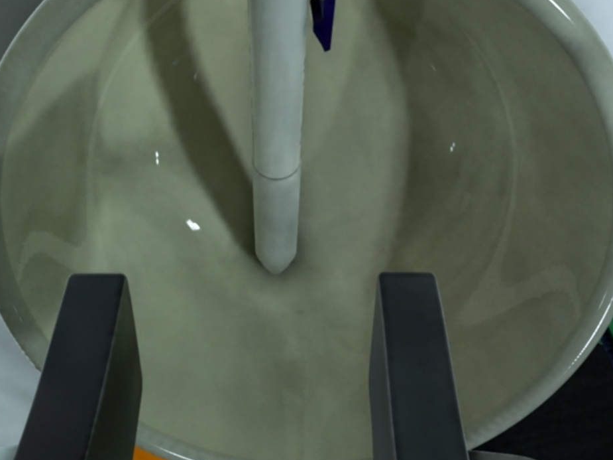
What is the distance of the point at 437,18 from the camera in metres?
0.201

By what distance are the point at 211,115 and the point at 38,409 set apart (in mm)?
136

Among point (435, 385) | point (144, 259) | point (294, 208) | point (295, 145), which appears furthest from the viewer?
point (144, 259)

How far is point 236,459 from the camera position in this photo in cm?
20.5

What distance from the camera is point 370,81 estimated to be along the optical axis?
8.51 inches

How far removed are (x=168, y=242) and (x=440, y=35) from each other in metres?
0.085

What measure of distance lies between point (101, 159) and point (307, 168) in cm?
5.2

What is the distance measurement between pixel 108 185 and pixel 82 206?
10 millimetres

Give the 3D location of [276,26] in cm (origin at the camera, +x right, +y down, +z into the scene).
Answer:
(-0.5, -3.3, 14.8)

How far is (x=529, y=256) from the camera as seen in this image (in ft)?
0.675

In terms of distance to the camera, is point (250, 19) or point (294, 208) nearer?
point (250, 19)

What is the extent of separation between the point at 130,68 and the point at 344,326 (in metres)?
0.085

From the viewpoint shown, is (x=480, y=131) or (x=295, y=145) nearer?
(x=295, y=145)

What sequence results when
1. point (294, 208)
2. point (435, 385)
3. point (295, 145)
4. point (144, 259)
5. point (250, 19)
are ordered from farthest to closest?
point (144, 259), point (294, 208), point (295, 145), point (250, 19), point (435, 385)

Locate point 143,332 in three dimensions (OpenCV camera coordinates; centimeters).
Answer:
(-3.9, 2.5, 21.5)

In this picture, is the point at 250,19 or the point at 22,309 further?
the point at 22,309

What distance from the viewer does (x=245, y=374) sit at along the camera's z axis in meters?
0.223

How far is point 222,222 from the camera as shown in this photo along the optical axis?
9.18 inches

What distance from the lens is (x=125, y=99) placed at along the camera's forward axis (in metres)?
0.209

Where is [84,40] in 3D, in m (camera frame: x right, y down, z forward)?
(-0.043, -0.037, 0.175)

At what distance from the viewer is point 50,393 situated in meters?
0.094

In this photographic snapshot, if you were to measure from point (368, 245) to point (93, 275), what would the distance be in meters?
0.133

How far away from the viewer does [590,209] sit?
18.2 cm
